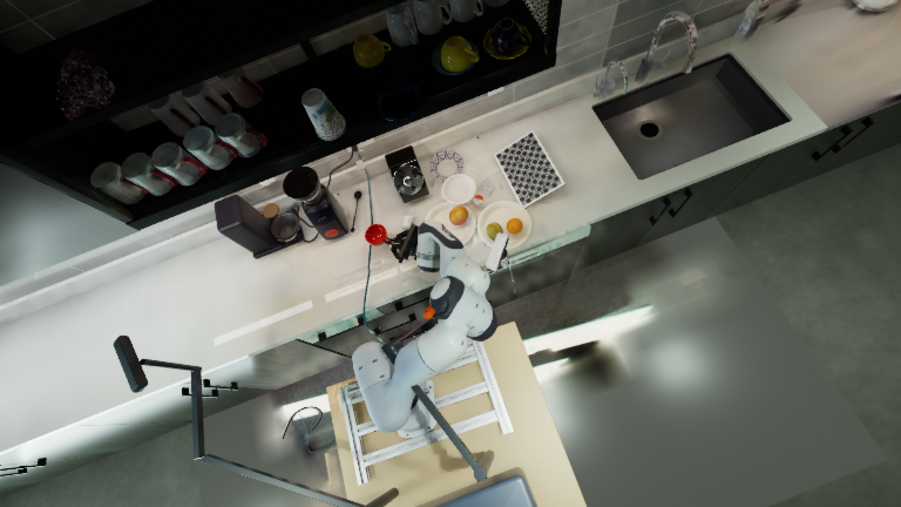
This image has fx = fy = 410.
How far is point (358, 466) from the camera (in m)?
1.400
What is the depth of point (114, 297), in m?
1.855
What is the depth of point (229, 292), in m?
1.781
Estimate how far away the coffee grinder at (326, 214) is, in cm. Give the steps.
Actual span ≈ 15.1 cm
Edges: (313, 226), (340, 204)
Span in the image = √((340 − 313)² + (226 − 204)²) = 35 px
Distance = focal length × actual span ÷ span in the image = 410 × 15.1 ÷ 35 = 176.9 cm
